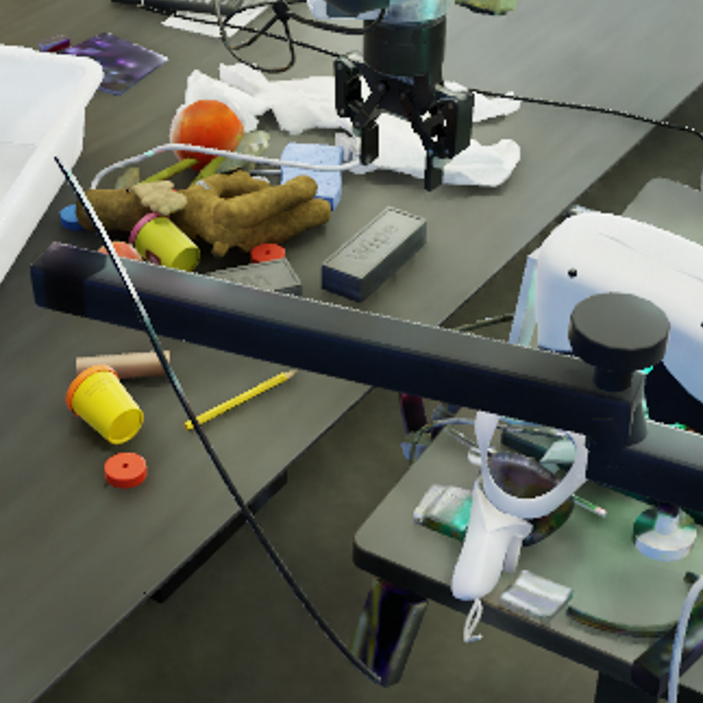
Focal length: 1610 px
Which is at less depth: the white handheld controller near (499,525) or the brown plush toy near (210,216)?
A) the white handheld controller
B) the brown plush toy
A
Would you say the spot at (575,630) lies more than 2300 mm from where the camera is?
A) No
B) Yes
A
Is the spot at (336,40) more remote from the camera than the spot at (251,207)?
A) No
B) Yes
B
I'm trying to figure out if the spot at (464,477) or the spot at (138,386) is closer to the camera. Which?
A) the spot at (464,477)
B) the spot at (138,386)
A
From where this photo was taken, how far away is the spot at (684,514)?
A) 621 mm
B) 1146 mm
B
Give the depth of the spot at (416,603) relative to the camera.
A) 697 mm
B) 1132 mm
B
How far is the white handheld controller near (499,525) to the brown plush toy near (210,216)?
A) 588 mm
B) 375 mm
A
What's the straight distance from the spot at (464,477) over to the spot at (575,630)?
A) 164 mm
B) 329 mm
A
